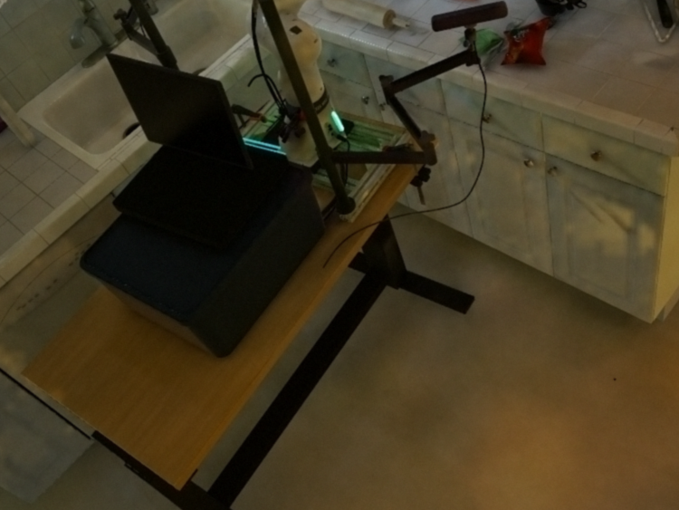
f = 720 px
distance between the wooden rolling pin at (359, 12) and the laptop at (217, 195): 2.8 feet.
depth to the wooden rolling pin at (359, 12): 7.3 feet.
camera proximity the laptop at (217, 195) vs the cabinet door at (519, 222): The laptop.
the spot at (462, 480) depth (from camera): 7.3 feet.
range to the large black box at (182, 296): 5.3 feet.
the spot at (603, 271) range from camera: 7.3 feet.
